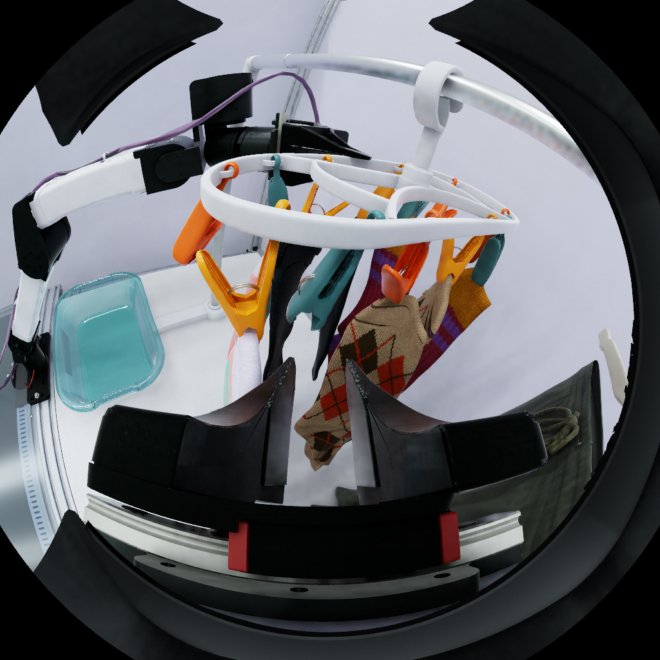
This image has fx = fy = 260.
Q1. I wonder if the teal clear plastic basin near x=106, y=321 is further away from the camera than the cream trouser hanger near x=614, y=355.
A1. yes

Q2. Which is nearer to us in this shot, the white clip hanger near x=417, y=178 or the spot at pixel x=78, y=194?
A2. the white clip hanger near x=417, y=178

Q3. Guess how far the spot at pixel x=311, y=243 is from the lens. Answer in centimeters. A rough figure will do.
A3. 10 cm

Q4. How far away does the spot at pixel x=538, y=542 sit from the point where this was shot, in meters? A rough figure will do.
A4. 0.07 m

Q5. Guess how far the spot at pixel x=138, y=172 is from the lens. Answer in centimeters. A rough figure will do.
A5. 21 cm

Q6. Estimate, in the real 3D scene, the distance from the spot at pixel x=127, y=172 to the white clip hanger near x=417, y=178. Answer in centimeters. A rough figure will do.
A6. 31 cm

